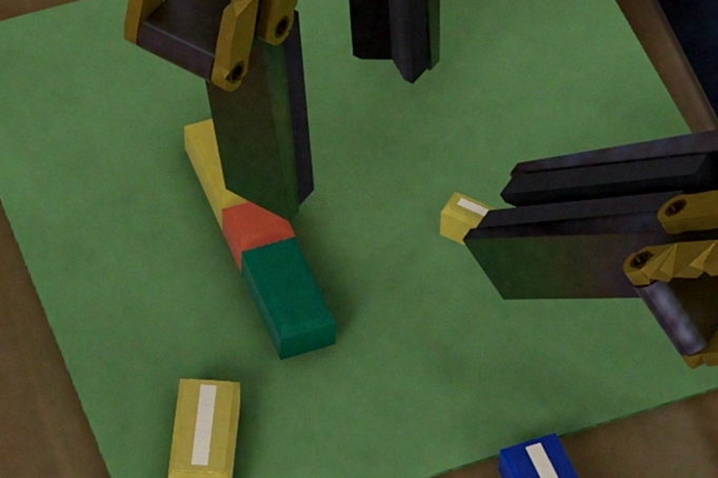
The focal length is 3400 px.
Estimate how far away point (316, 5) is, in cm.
100.5
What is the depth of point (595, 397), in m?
0.91
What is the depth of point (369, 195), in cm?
95.8
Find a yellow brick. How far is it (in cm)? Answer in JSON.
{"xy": [200, 404], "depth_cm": 89.3}
